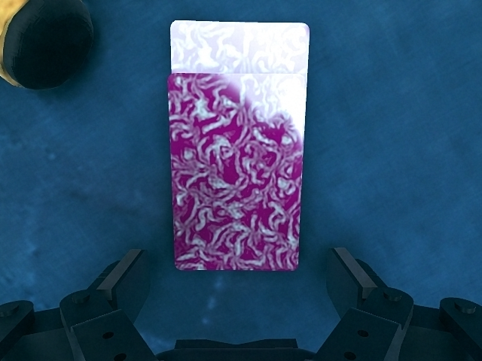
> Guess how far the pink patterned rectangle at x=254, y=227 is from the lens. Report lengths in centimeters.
14.5
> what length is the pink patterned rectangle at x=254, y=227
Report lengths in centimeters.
8.8
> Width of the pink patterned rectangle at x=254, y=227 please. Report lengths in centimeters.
5.7
